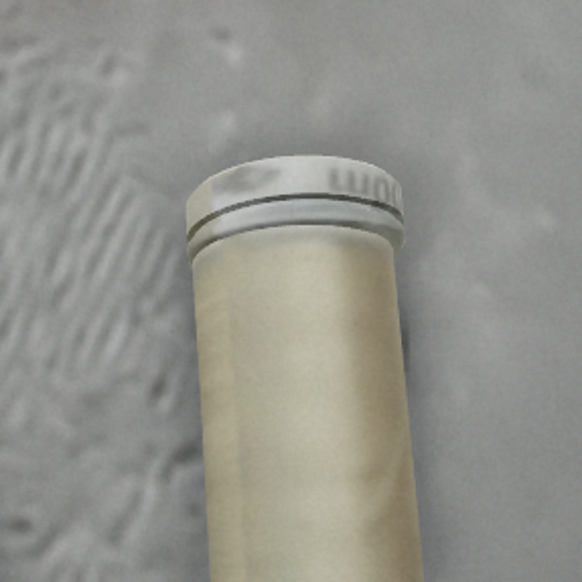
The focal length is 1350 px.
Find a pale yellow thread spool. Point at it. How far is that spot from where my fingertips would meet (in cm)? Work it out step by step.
Where the fingertips would meet: at (314, 470), depth ~ 10.7 cm
Pale yellow thread spool: at (301, 240), depth ~ 10.4 cm
Forward = object depth - fingertip depth = 10.4 - 10.7 = -0.3 cm
Right of the fingertips ~ -0.1 cm
Down from the fingertips ~ -1.8 cm
Straight-line distance = sqrt(forward**2 + right**2 + down**2) = sqrt((-0.3)**2 + (-0.1)**2 + (-1.8)**2) = 1.8 cm
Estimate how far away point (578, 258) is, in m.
0.12
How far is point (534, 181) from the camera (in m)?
0.12
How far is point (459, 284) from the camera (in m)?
0.12
